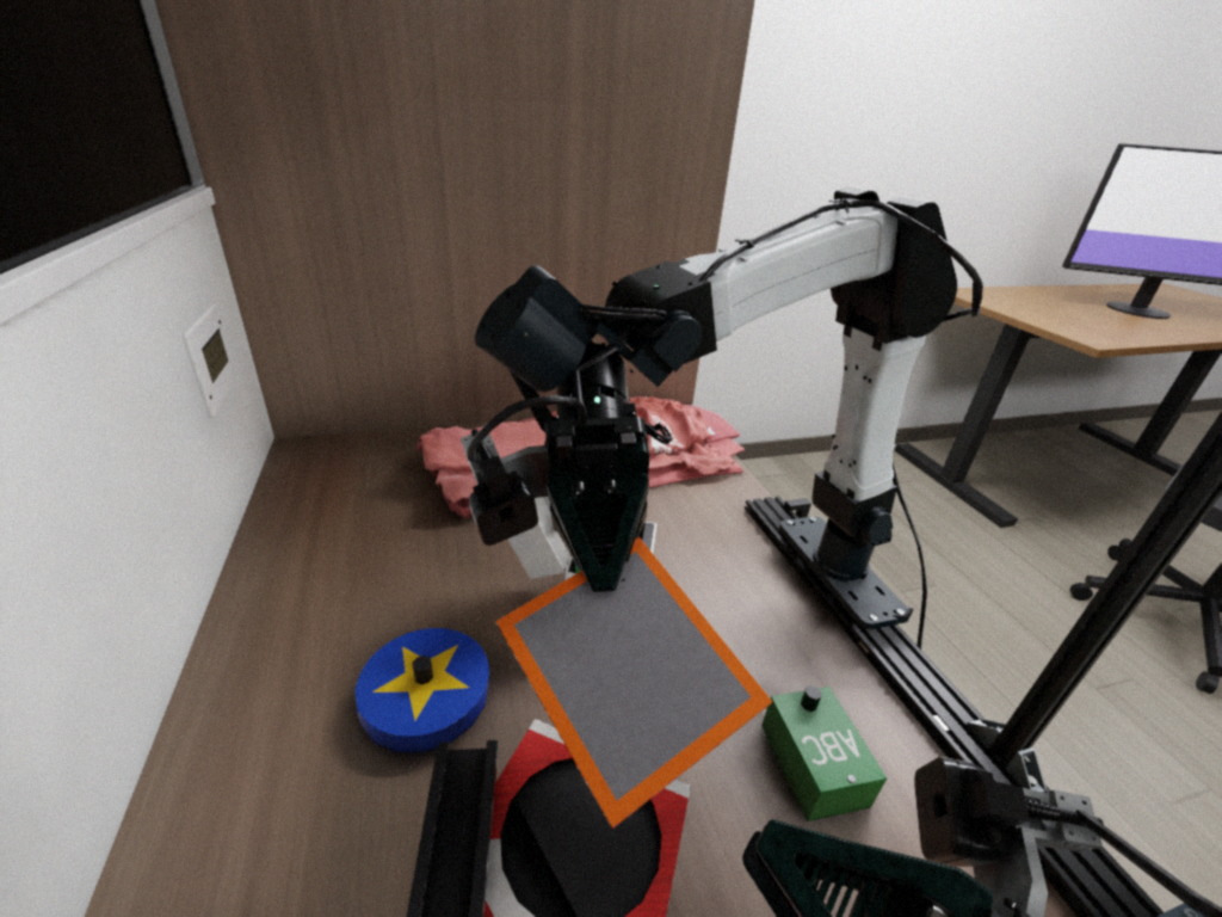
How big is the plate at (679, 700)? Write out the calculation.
Physical size ≈ 12.4 cm
Edges: (552, 587), (692, 765)
Size in pixels = √((692 − 552)² + (765 − 587)²) = 226 px
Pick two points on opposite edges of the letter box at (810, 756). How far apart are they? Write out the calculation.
Physical size ≈ 8.0 cm
Edges: (783, 770), (859, 734)
Size in pixels = √((859 − 783)² + (770 − 734)²) = 84 px
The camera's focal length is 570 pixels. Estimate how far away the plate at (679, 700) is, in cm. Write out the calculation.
Depth = focal length × physical size ÷ size in pixels = 570 × 12.4 ÷ 226 = 31.3 cm
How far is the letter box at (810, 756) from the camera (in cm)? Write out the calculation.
Depth = focal length × physical size ÷ size in pixels = 570 × 8.0 ÷ 84 = 54.3 cm
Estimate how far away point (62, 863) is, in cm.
41.3
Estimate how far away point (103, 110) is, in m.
0.581
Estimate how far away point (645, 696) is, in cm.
31.2
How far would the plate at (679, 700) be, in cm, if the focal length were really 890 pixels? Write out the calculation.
Depth = focal length × physical size ÷ size in pixels = 890 × 12.4 ÷ 226 = 48.8 cm
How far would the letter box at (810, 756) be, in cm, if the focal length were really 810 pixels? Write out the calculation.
Depth = focal length × physical size ÷ size in pixels = 810 × 8.0 ÷ 84 = 77.1 cm
